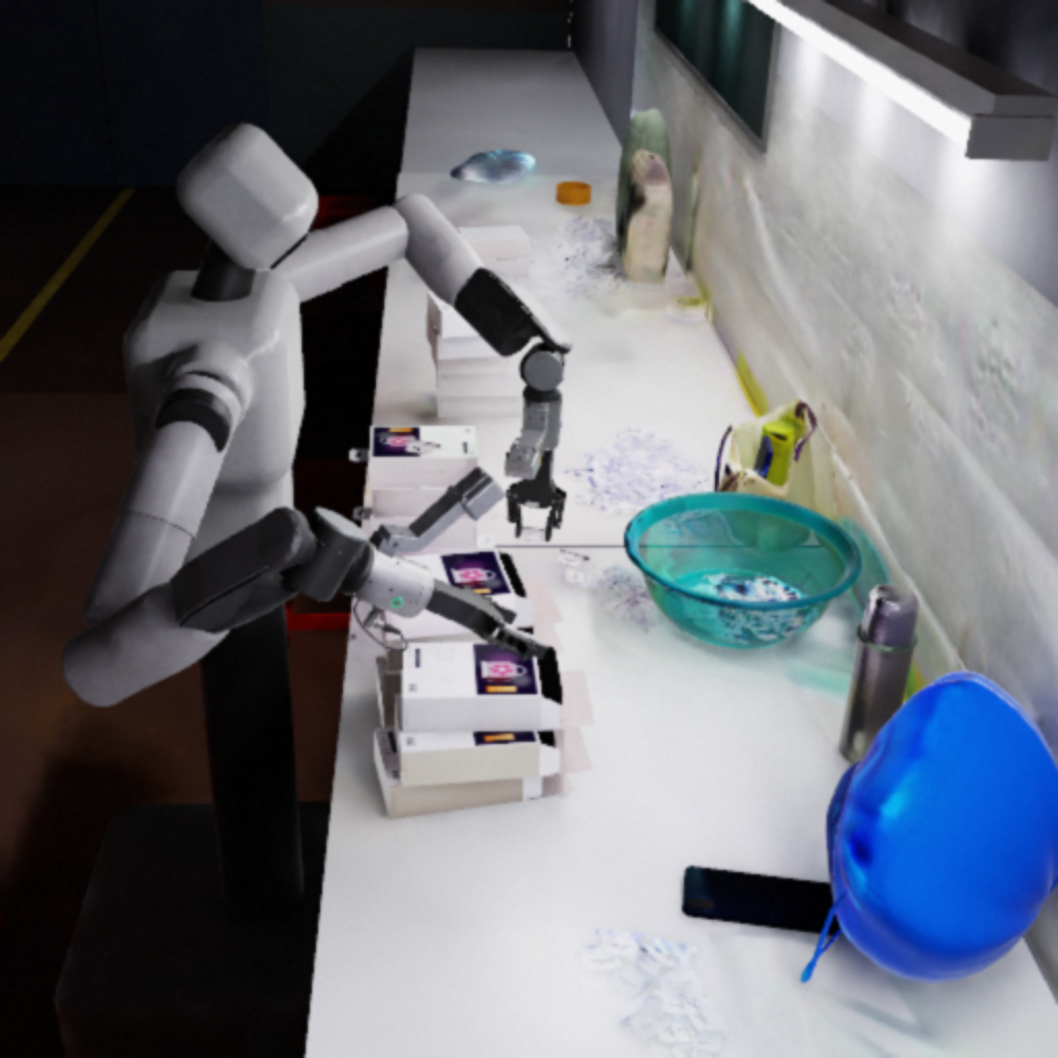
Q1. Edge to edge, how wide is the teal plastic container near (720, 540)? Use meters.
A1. 0.32 metres.

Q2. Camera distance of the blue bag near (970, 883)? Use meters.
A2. 1.27 metres.

